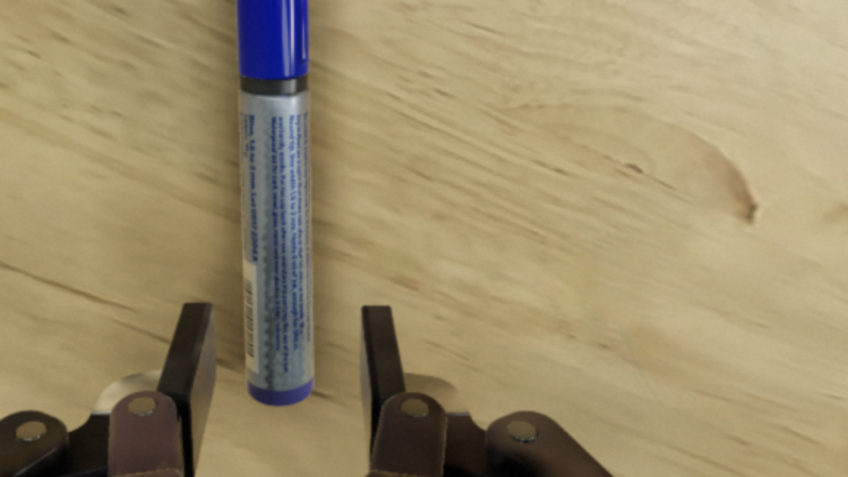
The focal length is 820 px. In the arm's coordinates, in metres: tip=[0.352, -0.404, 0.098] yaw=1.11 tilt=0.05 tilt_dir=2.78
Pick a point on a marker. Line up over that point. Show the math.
Marker: pixel (279, 305)
Spot straight below the gripper: (288, 304)
Offset right in the picture ≈ -0.002 m
Offset up in the picture ≈ 0.000 m
Picture right, in the arm's axes = (cos(yaw), sin(yaw)) = (cos(1.11), sin(1.11)) = (0.445, 0.896)
Picture up, in the arm's axes = (-sin(yaw), cos(yaw)) = (-0.896, 0.445)
Move = offset right × picture right + offset up × picture up = -0.002 × (0.445, 0.896) + 0.000 × (-0.896, 0.445) = (-0.001, -0.002) m
Target = tip + move = (0.352, -0.404) + (-0.001, -0.002) = (0.351, -0.406) m
Distance to move = √((-0.001)² + (-0.002)²) = 0.002 m
Lined up before the move (within 0.02 m)? 0.002 < 0.02, so yes
